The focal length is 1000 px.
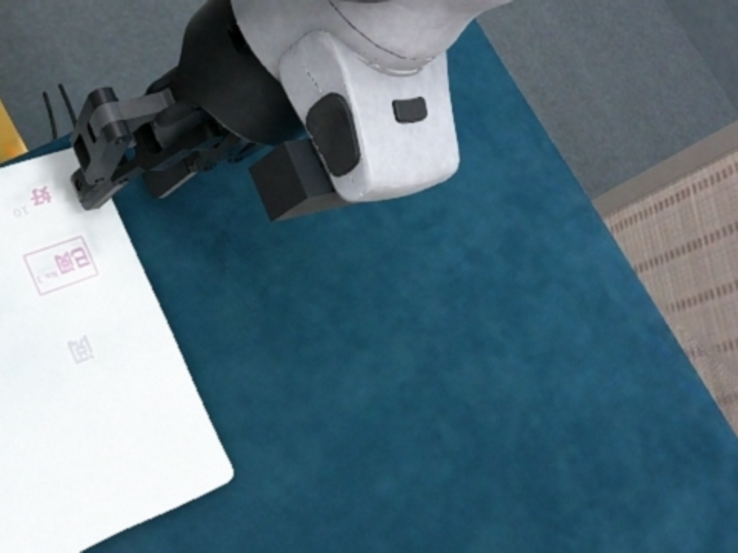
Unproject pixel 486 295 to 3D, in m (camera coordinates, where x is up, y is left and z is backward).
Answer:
(-0.013, -0.078, -0.665)

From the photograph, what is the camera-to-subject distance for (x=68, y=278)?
545 mm

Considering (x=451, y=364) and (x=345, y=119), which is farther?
(x=451, y=364)

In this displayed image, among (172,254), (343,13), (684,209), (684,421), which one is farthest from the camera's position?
(684,209)

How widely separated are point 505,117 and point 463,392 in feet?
0.67

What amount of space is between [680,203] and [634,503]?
67.0 centimetres

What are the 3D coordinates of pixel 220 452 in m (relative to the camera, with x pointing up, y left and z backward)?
(-0.097, 0.082, -0.552)

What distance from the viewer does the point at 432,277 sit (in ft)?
2.14

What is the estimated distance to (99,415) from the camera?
20.95 inches

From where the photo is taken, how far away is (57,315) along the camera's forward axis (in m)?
0.54

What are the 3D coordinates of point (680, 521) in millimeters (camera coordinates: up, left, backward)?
(-167, -212, -681)

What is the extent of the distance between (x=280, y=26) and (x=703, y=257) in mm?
946

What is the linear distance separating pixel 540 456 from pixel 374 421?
120 mm

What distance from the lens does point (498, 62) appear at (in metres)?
0.72

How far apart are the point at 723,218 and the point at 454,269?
65.1 cm

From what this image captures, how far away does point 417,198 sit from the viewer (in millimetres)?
663

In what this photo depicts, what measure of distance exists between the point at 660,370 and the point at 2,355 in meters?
0.44

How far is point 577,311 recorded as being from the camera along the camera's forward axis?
69.3 cm

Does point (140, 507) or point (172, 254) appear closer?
point (140, 507)

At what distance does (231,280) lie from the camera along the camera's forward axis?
59.2cm

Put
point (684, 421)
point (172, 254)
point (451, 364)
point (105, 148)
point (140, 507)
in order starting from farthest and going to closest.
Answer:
1. point (684, 421)
2. point (451, 364)
3. point (172, 254)
4. point (140, 507)
5. point (105, 148)

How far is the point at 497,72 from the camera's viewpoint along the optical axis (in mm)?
722

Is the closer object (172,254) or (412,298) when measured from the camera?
(172,254)
